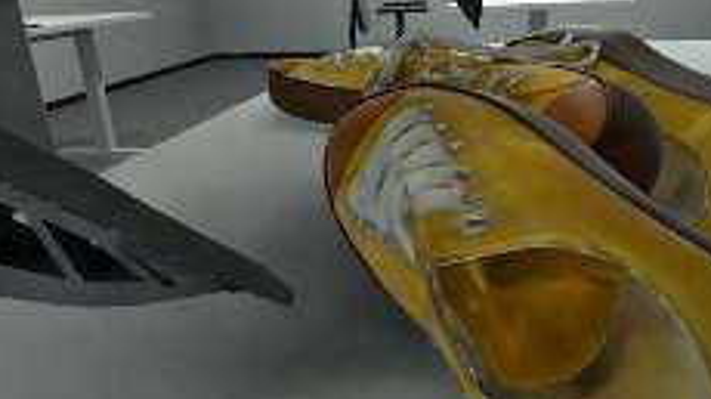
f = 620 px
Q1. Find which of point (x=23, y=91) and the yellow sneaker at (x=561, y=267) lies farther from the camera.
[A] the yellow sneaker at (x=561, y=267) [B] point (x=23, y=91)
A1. [B] point (x=23, y=91)

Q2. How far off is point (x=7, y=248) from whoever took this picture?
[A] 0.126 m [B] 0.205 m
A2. [A] 0.126 m

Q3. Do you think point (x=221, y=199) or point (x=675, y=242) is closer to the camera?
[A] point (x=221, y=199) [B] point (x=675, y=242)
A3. [B] point (x=675, y=242)

